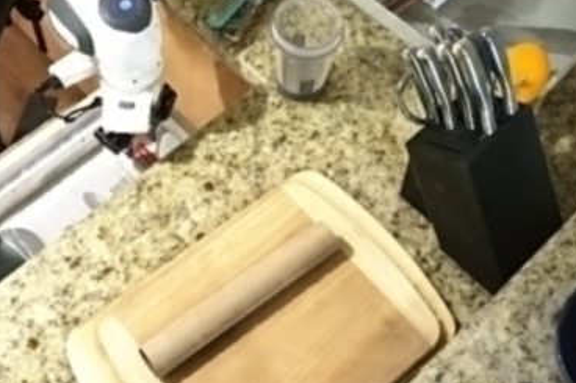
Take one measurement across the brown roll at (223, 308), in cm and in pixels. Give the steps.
Actual size ≈ 28.7 cm
Endpoints: (147, 364), (331, 230)
Size in the image = sqrt((331 - 147)^2 + (364 - 230)^2) = 228 px
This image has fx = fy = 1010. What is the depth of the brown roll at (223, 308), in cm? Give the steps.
Distance from the camera = focal length * actual size / size in the image = 1010 * 28.7 / 228 = 127.1 cm
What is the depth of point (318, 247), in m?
1.295
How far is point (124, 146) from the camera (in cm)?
152.0
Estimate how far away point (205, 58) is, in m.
1.713
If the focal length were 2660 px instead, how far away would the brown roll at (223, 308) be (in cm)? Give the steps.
Distance from the camera = focal length * actual size / size in the image = 2660 * 28.7 / 228 = 334.8 cm
